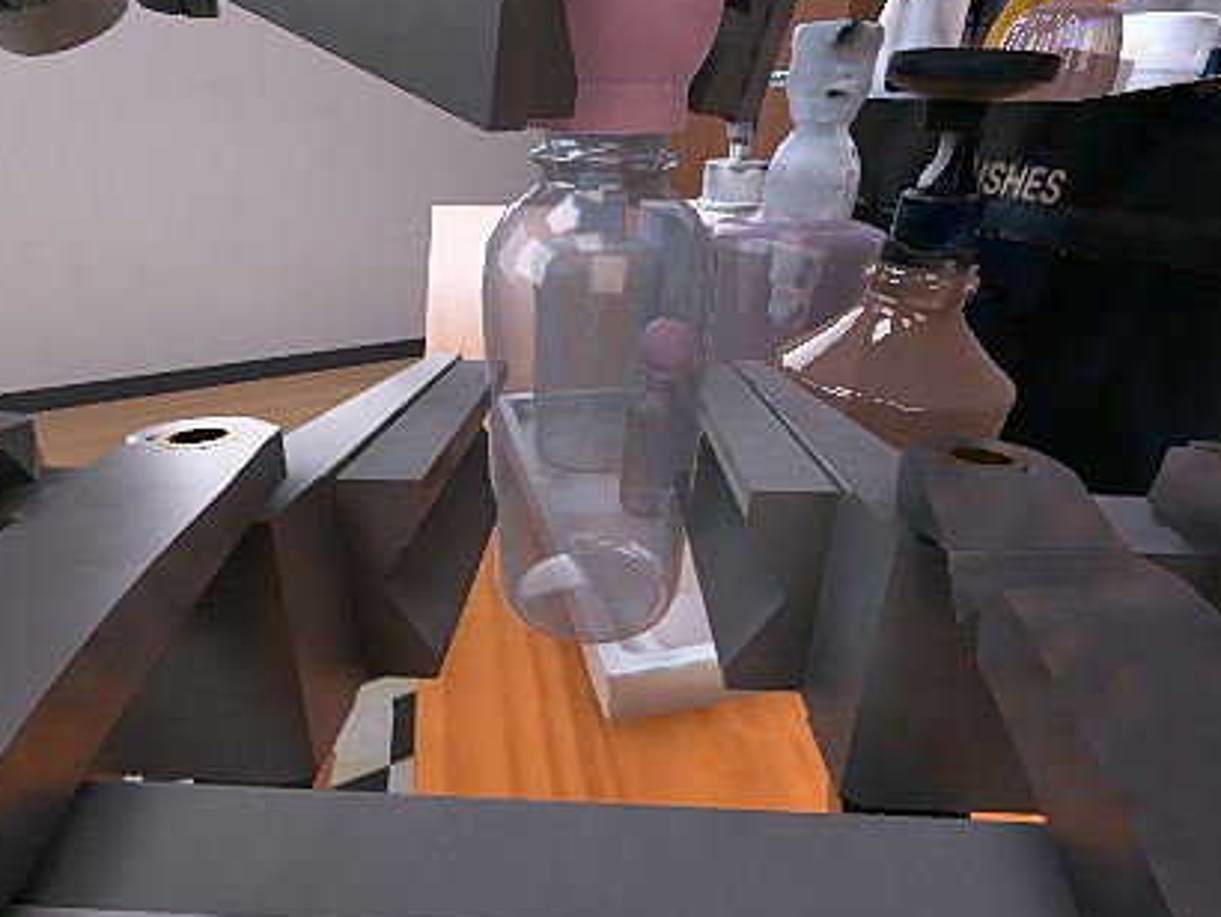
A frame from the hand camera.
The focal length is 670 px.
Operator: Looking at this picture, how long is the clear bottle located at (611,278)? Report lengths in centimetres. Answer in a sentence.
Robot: Judging from the image, the clear bottle located at (611,278) is about 6.8 centimeters long.
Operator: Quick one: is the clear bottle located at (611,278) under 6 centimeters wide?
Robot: Yes.
